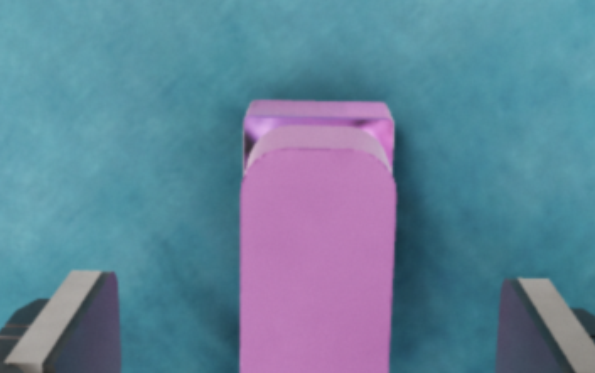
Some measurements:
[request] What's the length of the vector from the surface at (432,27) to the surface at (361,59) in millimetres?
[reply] approx. 16 millimeters
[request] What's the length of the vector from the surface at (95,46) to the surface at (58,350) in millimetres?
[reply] approx. 92 millimeters
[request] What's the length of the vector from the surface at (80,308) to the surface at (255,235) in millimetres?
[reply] approx. 41 millimeters
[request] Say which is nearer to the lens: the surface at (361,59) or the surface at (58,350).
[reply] the surface at (58,350)
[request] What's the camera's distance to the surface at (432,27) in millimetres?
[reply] approx. 195 millimeters
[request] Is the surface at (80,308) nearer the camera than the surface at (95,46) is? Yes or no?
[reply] yes
